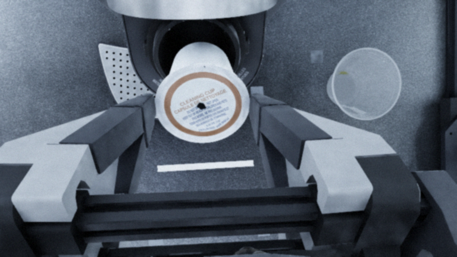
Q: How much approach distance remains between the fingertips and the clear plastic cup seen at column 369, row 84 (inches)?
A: 9.9 inches.
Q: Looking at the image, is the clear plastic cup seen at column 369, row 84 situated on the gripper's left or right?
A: From what I can see, right.
